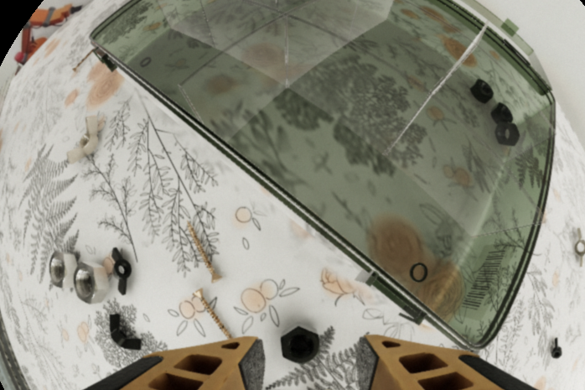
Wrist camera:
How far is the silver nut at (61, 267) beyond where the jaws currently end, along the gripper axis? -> 25 mm
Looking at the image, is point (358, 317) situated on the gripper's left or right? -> right
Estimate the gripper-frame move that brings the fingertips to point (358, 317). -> 25 mm right, 13 mm down, 34 mm forward
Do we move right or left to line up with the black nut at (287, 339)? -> left
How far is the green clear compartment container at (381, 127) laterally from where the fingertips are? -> 35 mm right
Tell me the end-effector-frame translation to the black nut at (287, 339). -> 10 mm left, 13 mm down, 19 mm forward
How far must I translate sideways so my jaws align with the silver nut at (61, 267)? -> 172 mm left
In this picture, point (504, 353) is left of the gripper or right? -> right
